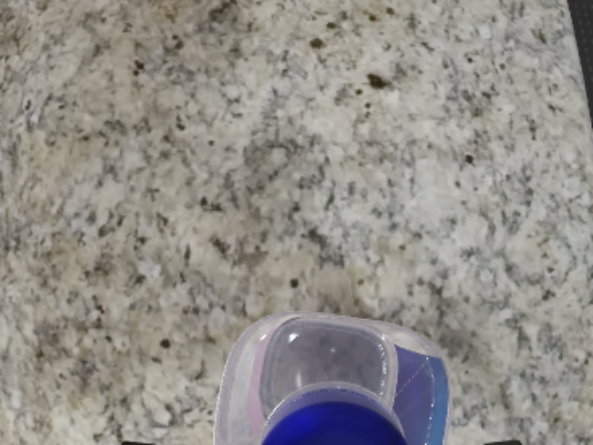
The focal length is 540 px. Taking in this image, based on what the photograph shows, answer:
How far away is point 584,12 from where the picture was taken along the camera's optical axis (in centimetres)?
120.8

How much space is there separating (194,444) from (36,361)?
0.327 ft

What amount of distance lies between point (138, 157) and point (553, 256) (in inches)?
9.32

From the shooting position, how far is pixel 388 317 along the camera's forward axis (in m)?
0.271

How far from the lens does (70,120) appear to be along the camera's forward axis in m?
0.298

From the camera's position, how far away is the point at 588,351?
261mm

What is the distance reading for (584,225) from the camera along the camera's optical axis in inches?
10.74

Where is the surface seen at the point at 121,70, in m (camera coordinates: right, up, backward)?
(-0.106, 0.089, -0.302)

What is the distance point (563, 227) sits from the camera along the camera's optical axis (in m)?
0.273

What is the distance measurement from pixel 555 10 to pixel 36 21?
342 millimetres

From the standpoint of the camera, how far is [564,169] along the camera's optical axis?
0.915 feet

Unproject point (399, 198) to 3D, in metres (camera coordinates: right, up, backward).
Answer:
(0.055, 0.012, -0.281)

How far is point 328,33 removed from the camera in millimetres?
300

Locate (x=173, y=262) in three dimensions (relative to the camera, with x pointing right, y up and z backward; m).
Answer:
(-0.065, -0.022, -0.281)

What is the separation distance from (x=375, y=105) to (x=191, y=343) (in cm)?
16.2

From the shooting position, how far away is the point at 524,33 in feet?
0.966
